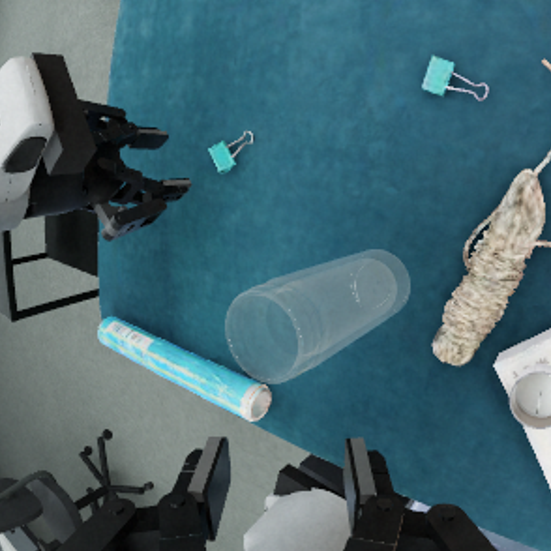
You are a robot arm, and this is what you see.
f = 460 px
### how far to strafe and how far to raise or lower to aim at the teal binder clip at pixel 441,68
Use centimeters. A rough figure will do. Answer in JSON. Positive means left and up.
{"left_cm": -12, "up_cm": 21}

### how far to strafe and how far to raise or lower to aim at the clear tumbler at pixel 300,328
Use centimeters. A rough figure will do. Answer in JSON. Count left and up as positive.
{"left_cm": 0, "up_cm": 2}

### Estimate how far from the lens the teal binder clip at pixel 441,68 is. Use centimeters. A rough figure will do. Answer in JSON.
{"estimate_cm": 34}

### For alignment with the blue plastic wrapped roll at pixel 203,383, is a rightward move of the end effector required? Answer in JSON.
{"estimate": false}

